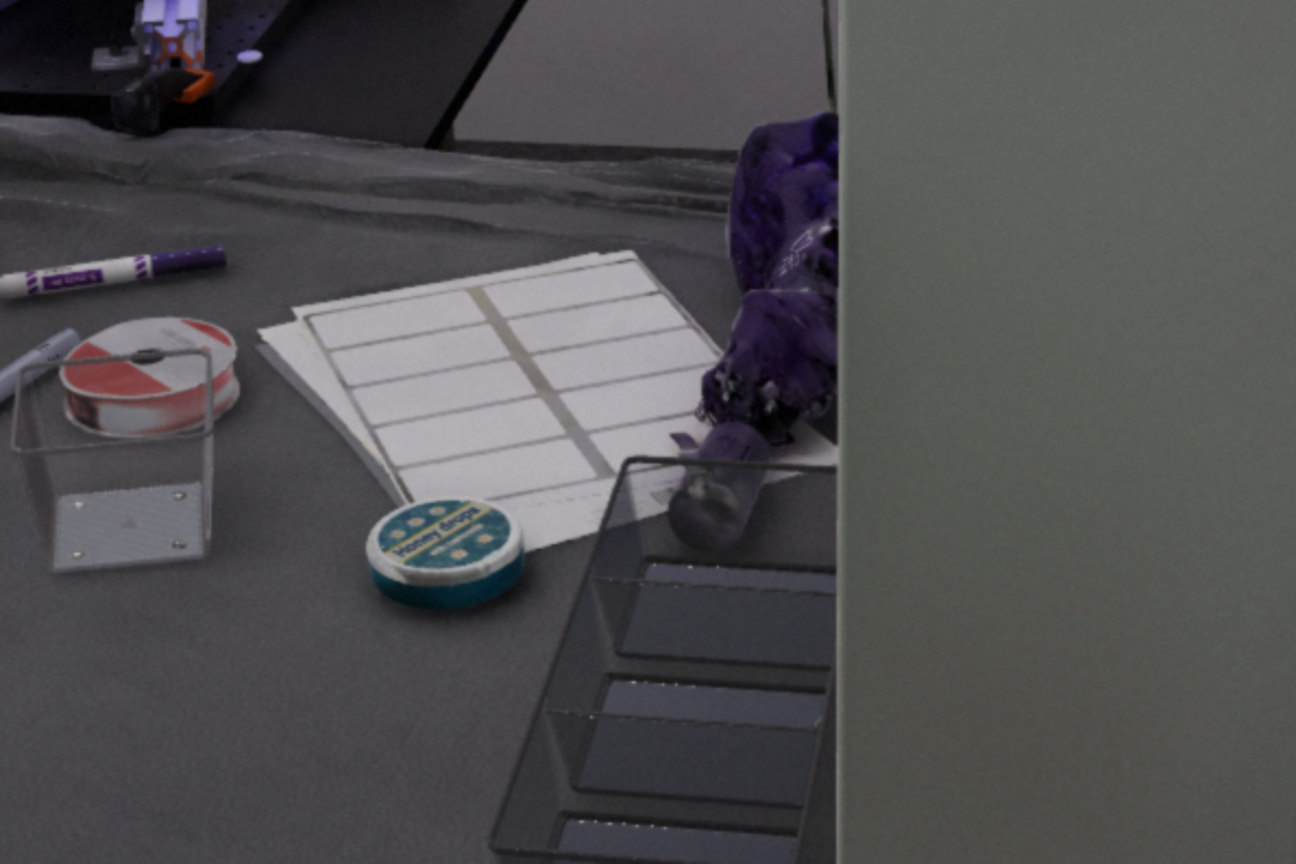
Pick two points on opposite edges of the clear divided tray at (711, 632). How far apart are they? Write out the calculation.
True size: about 12.7 cm
Edges: (544, 679), (825, 735)
Size in pixels = sqrt((825 - 544)^2 + (735 - 679)^2) = 287 px
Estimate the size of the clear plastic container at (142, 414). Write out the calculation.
True size: about 9.6 cm
Edges: (17, 469), (213, 452)
Size in pixels = sqrt((213 - 17)^2 + (469 - 452)^2) = 197 px
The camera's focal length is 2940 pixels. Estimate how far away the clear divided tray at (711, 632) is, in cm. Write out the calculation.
Depth = focal length * true size / size in pixels = 2940 * 12.7 / 287 = 130.1 cm
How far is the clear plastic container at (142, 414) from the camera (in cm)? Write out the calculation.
Depth = focal length * true size / size in pixels = 2940 * 9.6 / 197 = 143.3 cm
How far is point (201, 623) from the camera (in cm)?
143.7
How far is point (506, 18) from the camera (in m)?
2.23
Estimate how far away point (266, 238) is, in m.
1.84
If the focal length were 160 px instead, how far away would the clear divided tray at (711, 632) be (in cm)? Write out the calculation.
Depth = focal length * true size / size in pixels = 160 * 12.7 / 287 = 7.1 cm
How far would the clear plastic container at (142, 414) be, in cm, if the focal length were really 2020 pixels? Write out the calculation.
Depth = focal length * true size / size in pixels = 2020 * 9.6 / 197 = 98.4 cm
